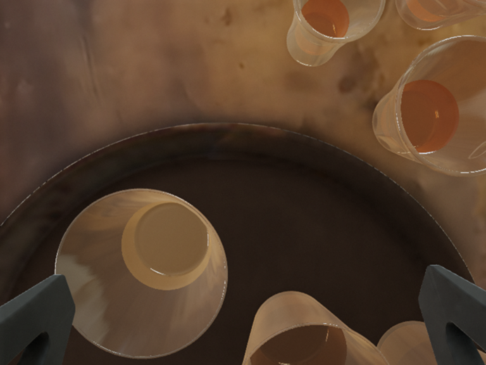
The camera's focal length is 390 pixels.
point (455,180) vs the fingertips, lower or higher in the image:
higher
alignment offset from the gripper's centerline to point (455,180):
right by 6 in and down by 2 in
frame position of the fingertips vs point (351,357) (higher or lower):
higher
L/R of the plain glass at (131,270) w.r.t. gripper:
left
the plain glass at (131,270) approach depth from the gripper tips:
4 in
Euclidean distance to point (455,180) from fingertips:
8 in
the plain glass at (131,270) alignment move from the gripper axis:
left by 3 in and down by 3 in
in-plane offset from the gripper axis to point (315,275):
right by 2 in and down by 4 in
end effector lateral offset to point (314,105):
right by 2 in
